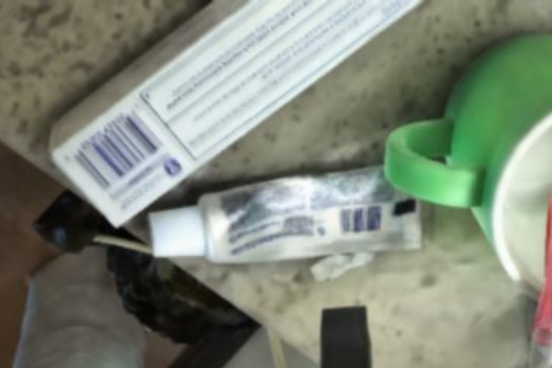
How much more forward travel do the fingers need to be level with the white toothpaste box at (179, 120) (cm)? 19.2
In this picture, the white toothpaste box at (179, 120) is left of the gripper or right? left
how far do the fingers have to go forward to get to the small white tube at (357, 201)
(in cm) 22.5
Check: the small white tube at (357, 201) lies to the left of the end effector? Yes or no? yes
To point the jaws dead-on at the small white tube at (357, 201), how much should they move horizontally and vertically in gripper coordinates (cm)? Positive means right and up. -2.0, -5.0
